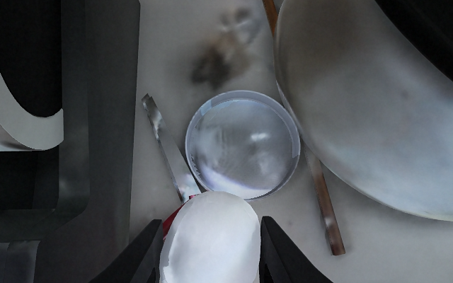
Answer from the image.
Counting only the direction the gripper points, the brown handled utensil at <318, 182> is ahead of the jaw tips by eighty-four millimetres.
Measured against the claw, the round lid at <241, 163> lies right.
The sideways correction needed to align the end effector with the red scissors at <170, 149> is twenty-nine millimetres left.
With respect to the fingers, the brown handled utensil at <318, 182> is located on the right.
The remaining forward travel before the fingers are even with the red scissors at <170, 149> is ninety-six millimetres.
